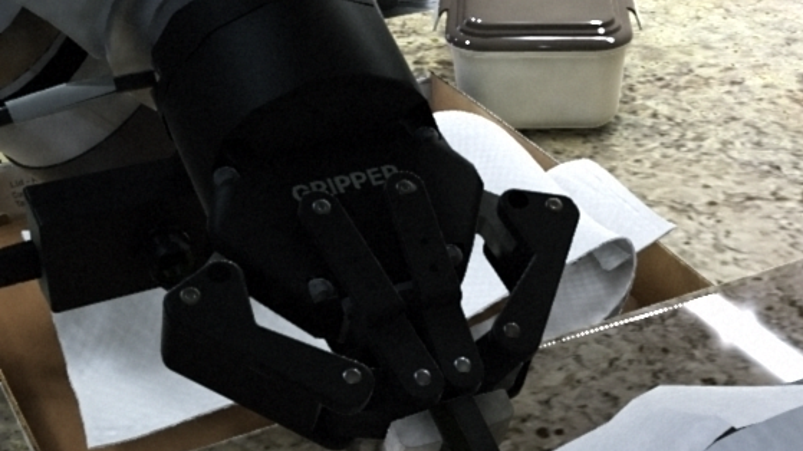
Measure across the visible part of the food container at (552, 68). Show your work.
Real span ≈ 12.3 cm
Opposite edges: (445, 38), (633, 38)
Span in the image = 633 - 445 = 188 px
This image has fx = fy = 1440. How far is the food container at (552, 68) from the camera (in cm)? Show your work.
Depth = focal length * real span / span in the image = 1440 * 12.3 / 188 = 94.2 cm
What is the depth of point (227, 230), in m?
0.394
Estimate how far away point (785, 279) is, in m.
0.572
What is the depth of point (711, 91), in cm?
103.1
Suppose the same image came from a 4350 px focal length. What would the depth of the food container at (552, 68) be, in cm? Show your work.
Depth = focal length * real span / span in the image = 4350 * 12.3 / 188 = 284.6 cm
